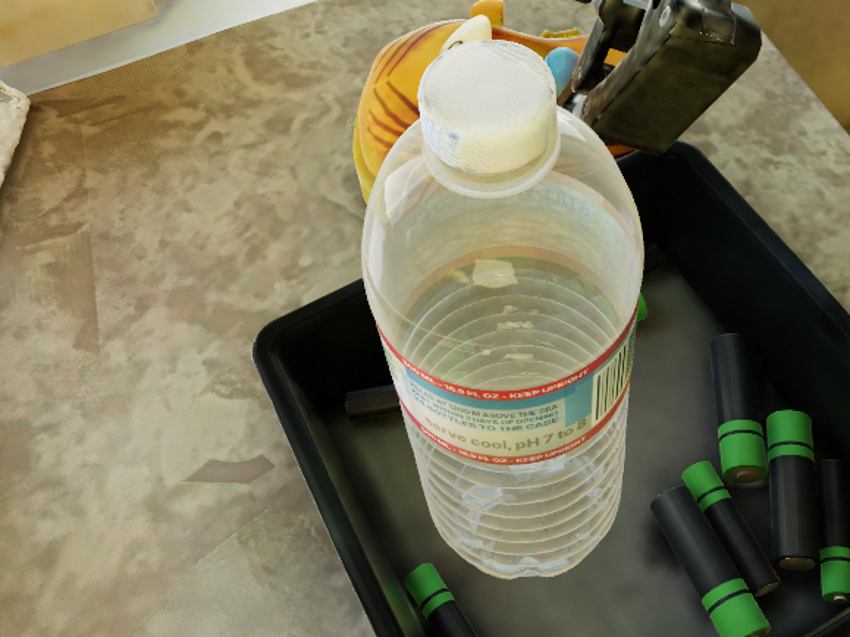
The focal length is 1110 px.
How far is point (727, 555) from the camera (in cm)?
33.9
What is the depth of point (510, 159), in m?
0.209
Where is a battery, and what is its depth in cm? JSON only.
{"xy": [736, 352], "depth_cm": 37.6}
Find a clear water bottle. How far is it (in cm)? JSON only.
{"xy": [539, 253], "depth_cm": 21.9}
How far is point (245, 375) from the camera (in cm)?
41.2
